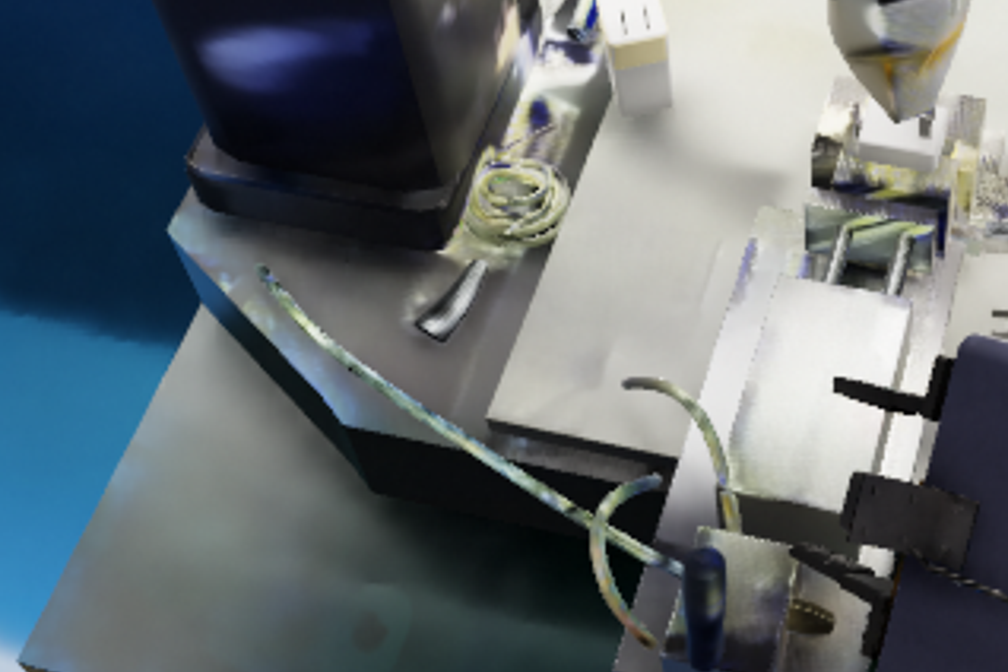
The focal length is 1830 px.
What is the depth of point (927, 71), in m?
0.838
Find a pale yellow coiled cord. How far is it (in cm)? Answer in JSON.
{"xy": [486, 226], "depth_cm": 100.8}
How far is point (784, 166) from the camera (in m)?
1.024
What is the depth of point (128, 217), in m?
2.230
